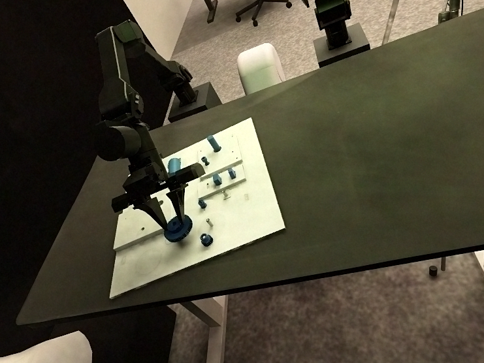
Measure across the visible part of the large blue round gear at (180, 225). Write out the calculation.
Actual size: about 6.1 cm
Edge pixels: (167, 239), (189, 217)
Size in pixels = sqrt((189 - 167)^2 + (239 - 217)^2) = 31 px
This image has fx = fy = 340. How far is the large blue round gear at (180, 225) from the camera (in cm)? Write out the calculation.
Distance from the camera = focal length * actual size / size in pixels = 340 * 6.1 / 31 = 66.9 cm
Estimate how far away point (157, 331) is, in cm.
141.5
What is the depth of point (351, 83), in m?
0.834
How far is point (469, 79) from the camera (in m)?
0.682
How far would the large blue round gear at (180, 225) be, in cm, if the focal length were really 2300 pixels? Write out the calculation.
Distance from the camera = focal length * actual size / size in pixels = 2300 * 6.1 / 31 = 452.6 cm
